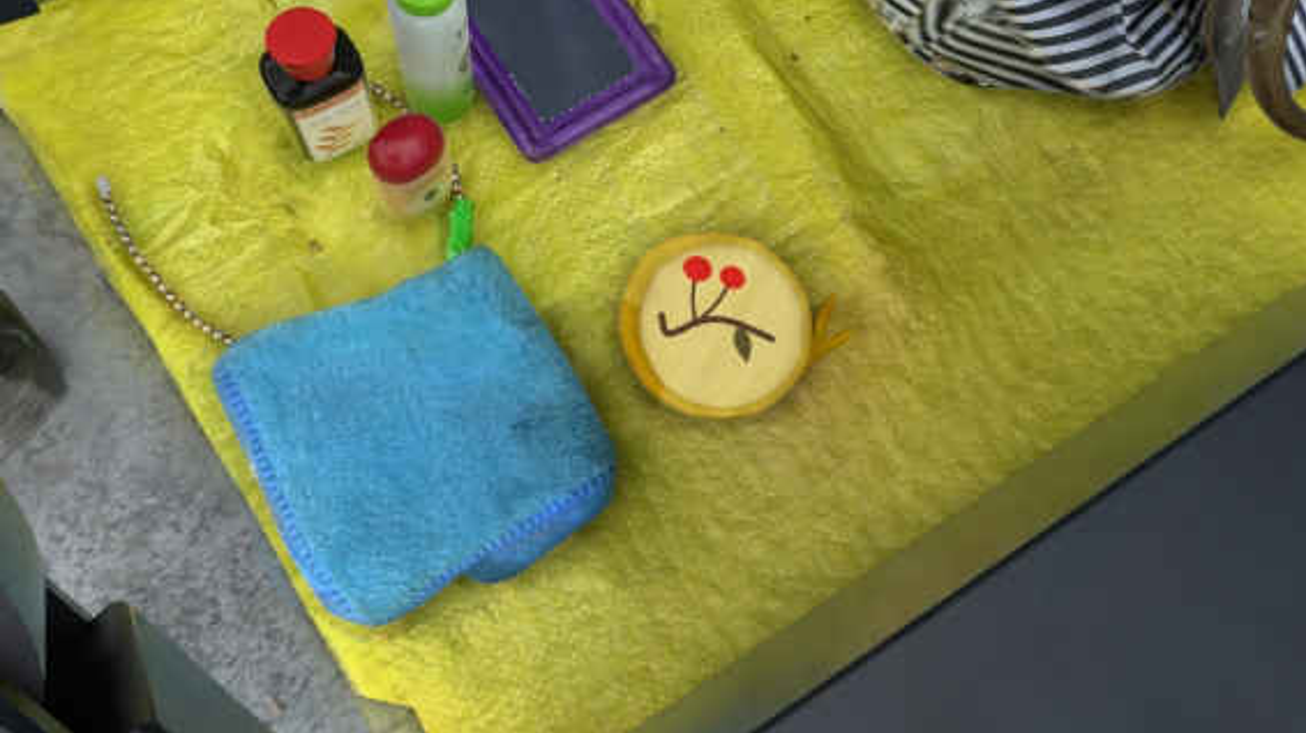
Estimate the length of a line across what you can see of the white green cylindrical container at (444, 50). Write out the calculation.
Physical span ≈ 3.3 cm
Endpoints: (397, 57), (470, 47)
Apparent span = √((470 - 397)² + (57 - 47)²) = 74 px
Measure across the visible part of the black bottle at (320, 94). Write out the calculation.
Physical span ≈ 4.2 cm
Endpoints: (279, 114), (366, 73)
Apparent span = √((366 - 279)² + (114 - 73)²) = 96 px
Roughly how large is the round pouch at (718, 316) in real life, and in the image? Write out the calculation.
Physical span ≈ 9.6 cm
Endpoints: (655, 246), (786, 392)
Apparent span = √((786 - 655)² + (392 - 246)²) = 196 px
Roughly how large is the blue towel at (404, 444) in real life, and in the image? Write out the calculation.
Physical span ≈ 14.4 cm
Endpoints: (268, 505), (574, 369)
Apparent span = √((574 - 268)² + (505 - 369)²) = 335 px
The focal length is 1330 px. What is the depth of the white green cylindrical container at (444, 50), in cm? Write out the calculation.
Depth = focal length × physical span / apparent span = 1330 × 3.3 / 74 = 59.3 cm
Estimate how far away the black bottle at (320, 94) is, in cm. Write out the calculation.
Depth = focal length × physical span / apparent span = 1330 × 4.2 / 96 = 58.2 cm
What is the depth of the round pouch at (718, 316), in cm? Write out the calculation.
Depth = focal length × physical span / apparent span = 1330 × 9.6 / 196 = 65.1 cm
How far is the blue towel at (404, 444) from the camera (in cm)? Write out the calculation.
Depth = focal length × physical span / apparent span = 1330 × 14.4 / 335 = 57.2 cm
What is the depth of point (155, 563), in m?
0.597
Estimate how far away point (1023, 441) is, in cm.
67.2
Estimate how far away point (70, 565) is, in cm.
59.1
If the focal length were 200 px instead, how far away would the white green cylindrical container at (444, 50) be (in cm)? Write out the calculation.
Depth = focal length × physical span / apparent span = 200 × 3.3 / 74 = 8.9 cm
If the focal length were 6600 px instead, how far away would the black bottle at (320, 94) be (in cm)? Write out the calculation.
Depth = focal length × physical span / apparent span = 6600 × 4.2 / 96 = 288.8 cm
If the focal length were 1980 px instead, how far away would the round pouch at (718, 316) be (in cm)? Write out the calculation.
Depth = focal length × physical span / apparent span = 1980 × 9.6 / 196 = 97.0 cm
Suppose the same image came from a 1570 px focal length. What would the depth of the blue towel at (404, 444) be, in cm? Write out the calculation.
Depth = focal length × physical span / apparent span = 1570 × 14.4 / 335 = 67.5 cm
